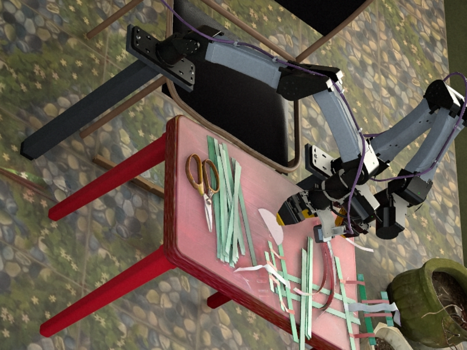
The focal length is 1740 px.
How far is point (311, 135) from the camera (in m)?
5.533
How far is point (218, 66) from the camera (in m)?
4.736
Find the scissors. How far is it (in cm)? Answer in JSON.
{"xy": [207, 203], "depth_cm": 406.6}
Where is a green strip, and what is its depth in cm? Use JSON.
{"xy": [236, 185], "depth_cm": 418.8}
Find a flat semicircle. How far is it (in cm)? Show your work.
Pixel: (272, 225)
Edges: (264, 209), (282, 241)
Apparent size = √((282 - 264)² + (241 - 209)²) = 37 px
Real size ≈ 9.1 cm
Distance from the camera = focal length × real size / apparent size = 1740 × 9.1 / 37 = 427.9 cm
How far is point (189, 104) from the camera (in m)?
4.553
